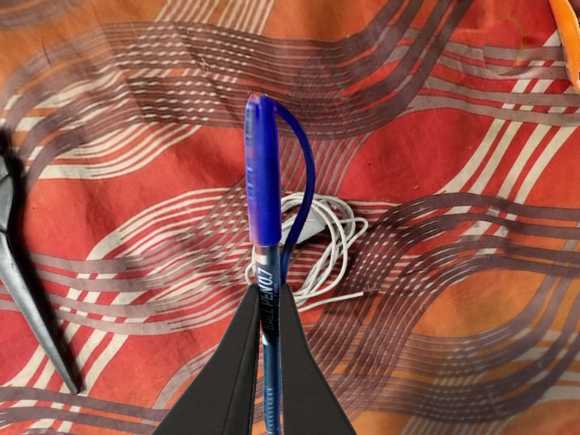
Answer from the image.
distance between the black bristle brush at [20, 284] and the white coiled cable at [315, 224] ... 19.3 centimetres.
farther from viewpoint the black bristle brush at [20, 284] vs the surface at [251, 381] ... The black bristle brush at [20, 284].
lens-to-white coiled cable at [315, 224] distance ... 20.0 centimetres.
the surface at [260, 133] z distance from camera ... 9.3 centimetres.
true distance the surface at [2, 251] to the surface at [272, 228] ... 20.9 centimetres.
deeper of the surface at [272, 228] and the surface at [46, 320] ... The surface at [46, 320].
